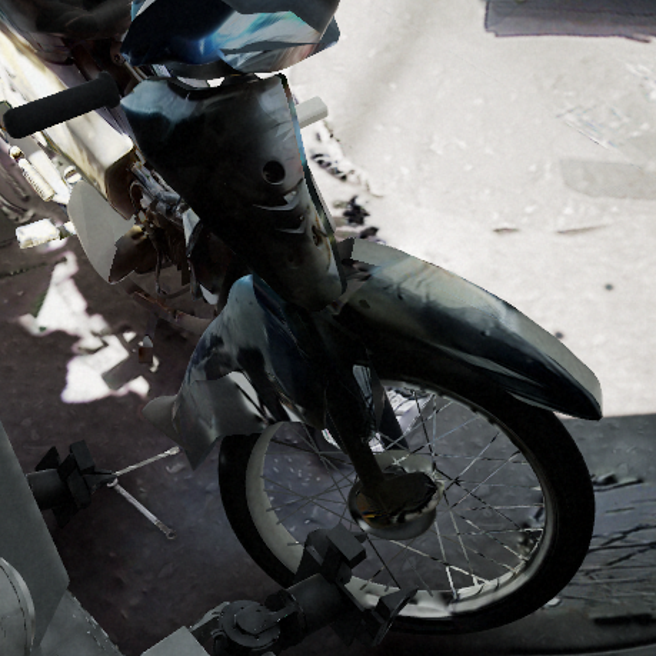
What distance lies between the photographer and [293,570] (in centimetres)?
235.3

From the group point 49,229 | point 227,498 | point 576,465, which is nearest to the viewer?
point 576,465

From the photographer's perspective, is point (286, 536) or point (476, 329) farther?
point (286, 536)

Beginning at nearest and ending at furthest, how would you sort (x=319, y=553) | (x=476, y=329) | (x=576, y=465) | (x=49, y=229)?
(x=319, y=553) → (x=476, y=329) → (x=576, y=465) → (x=49, y=229)

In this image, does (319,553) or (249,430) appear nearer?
(319,553)

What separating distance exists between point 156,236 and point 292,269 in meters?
0.53

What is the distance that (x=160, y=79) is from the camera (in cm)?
187.4

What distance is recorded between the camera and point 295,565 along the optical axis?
235.0cm

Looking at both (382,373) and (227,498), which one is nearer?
(382,373)

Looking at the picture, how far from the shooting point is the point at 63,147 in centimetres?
243.3

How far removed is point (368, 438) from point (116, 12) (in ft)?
2.39

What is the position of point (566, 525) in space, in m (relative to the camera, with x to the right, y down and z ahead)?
(0.319, 0.264, 2.148)

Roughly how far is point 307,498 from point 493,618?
1.040 ft

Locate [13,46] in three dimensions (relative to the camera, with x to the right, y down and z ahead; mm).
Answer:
(-480, -430, 2428)

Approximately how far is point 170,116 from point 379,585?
870mm

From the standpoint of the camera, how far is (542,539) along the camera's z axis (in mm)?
2196

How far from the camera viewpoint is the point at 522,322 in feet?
6.58

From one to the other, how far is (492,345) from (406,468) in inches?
12.02

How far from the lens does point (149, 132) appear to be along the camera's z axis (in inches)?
72.25

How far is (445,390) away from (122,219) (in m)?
0.62

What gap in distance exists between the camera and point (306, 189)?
1.86 m

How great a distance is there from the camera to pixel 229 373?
2.10m

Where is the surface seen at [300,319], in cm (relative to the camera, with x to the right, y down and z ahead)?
(-3.4, -1.1, 199.4)
